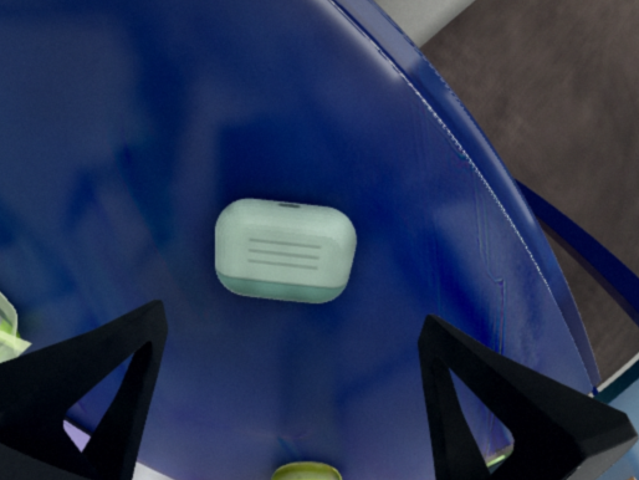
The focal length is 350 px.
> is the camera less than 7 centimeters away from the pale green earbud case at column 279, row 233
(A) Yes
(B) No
B
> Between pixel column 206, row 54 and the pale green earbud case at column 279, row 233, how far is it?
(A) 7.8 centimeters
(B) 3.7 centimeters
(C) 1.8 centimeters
A
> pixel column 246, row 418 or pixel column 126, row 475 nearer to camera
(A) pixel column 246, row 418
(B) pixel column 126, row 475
B
